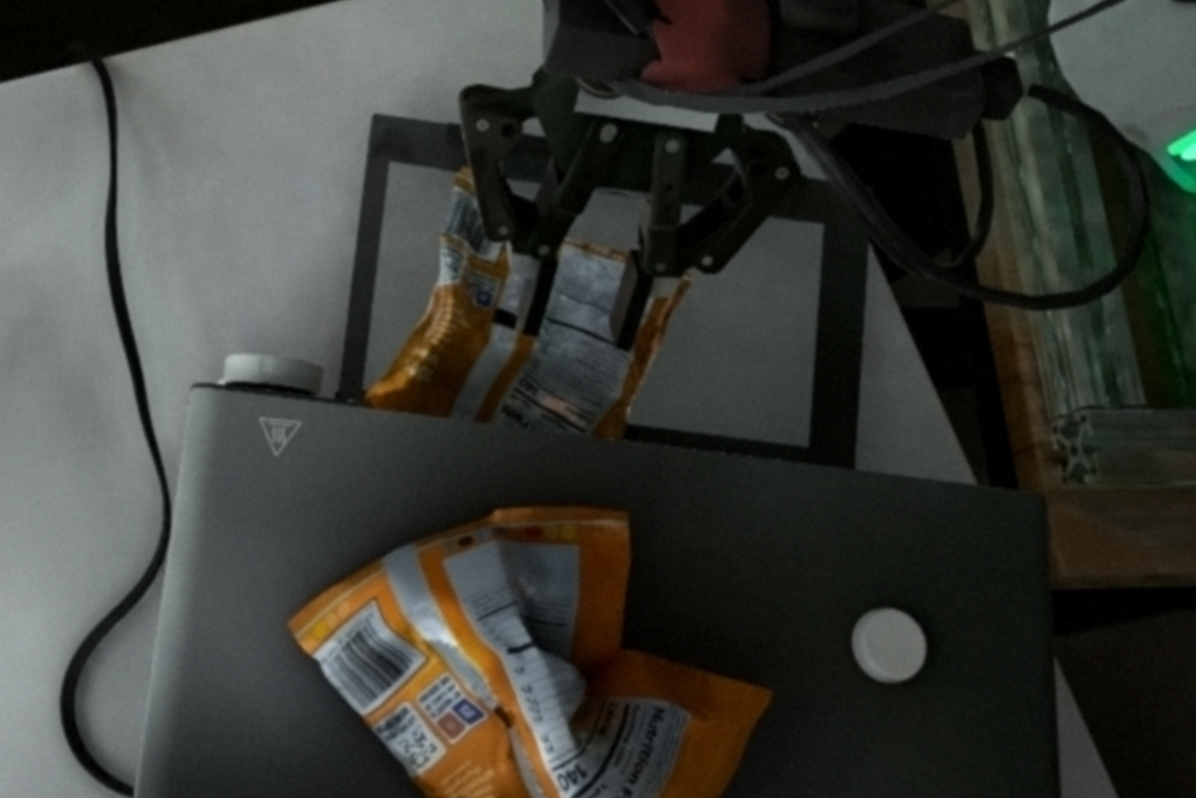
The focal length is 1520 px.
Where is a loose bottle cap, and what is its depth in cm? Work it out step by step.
Pixel: (886, 655)
Opposite edges: (888, 608), (888, 682)
Span in pixels = 682 − 608 = 74 px
Real span ≈ 2.8 cm
Distance from the camera = focal length × real span ÷ span in pixels = 1520 × 2.8 ÷ 74 = 57.5 cm
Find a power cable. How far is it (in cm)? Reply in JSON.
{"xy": [116, 786], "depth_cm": 71.8}
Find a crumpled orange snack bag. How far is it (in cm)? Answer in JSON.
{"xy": [538, 652], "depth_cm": 51.6}
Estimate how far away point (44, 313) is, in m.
0.80
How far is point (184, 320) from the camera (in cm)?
80.5
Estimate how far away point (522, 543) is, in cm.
55.1
